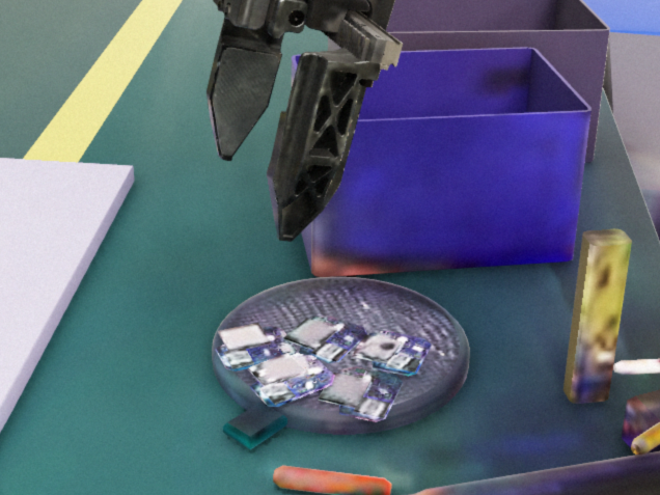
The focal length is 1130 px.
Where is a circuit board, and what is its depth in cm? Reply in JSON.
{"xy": [267, 346], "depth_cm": 53.3}
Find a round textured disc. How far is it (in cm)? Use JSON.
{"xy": [310, 296], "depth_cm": 57.5}
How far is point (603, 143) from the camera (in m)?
0.785
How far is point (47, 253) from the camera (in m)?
0.605
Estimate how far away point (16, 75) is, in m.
0.879
